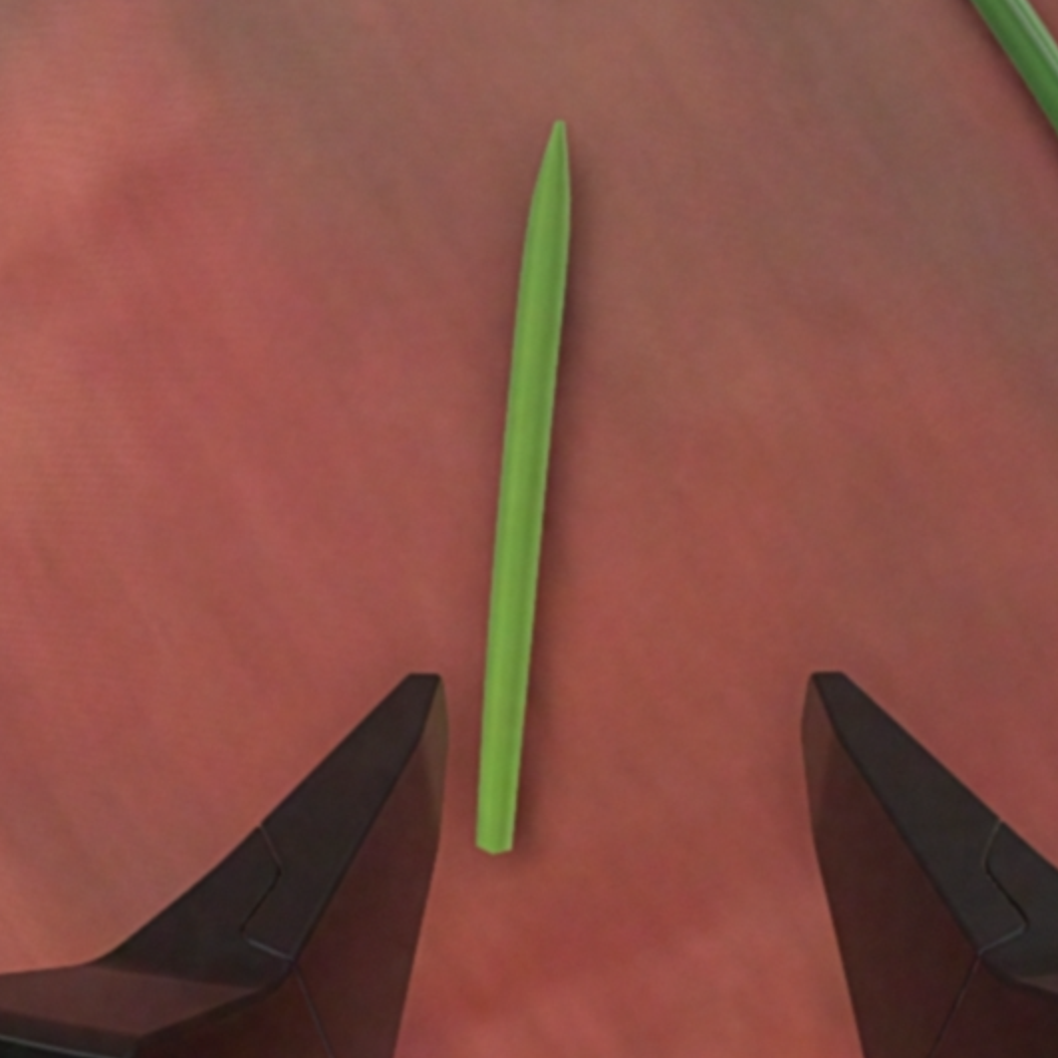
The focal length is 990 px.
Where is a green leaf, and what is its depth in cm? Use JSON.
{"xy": [501, 764], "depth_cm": 14.3}
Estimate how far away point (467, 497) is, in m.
0.145
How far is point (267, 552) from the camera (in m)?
0.145
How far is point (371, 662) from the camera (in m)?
0.145
